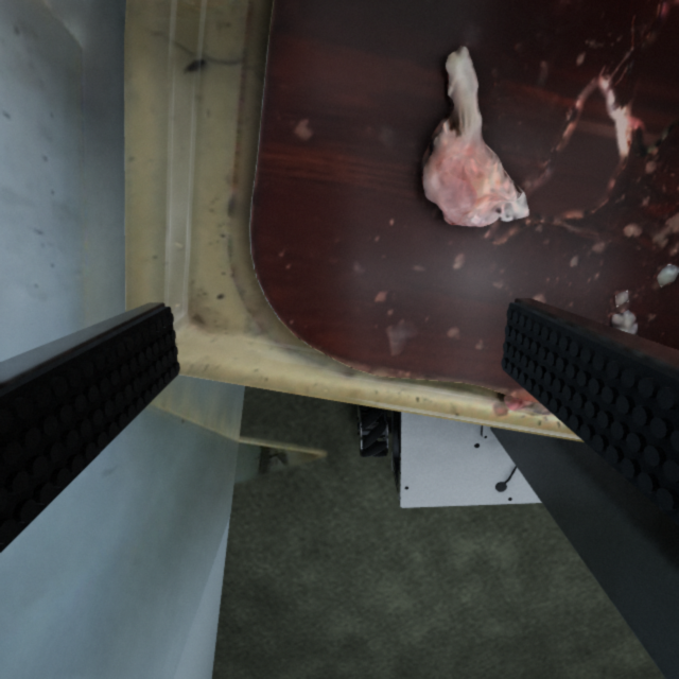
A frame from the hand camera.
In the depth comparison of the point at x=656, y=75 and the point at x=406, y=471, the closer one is the point at x=656, y=75.
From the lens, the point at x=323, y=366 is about 28.6 centimetres away.
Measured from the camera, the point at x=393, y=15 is 21.0 centimetres away.
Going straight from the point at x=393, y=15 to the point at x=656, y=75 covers 14.7 centimetres.
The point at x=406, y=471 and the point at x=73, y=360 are 99.6 centimetres apart.
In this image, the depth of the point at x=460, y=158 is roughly 21.6 centimetres.
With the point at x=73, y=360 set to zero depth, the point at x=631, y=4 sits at 13.9 centimetres.
